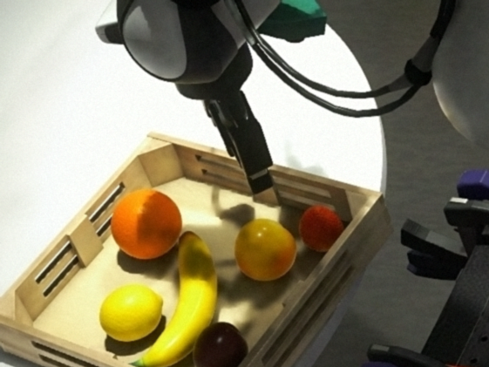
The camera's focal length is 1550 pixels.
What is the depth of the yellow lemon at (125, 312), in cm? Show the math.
Physical size ≈ 6.0 cm
Edges: (99, 312), (161, 312)
Size in the image = 161 − 99 = 62 px
Distance = focal length × physical size / size in the image = 1550 × 6.0 / 62 = 150.0 cm
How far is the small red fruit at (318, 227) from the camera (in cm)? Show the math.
Physical size ≈ 4.3 cm
Edges: (306, 245), (332, 210)
Size in the image = √((332 − 306)² + (245 − 210)²) = 44 px
Distance = focal length × physical size / size in the image = 1550 × 4.3 / 44 = 151.5 cm
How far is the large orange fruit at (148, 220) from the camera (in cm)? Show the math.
Physical size ≈ 7.2 cm
Edges: (121, 249), (171, 198)
Size in the image = √((171 − 121)² + (249 − 198)²) = 71 px
Distance = focal length × physical size / size in the image = 1550 × 7.2 / 71 = 157.2 cm
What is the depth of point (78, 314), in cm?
156.6
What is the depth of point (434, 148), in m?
2.737
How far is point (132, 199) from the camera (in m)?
1.564
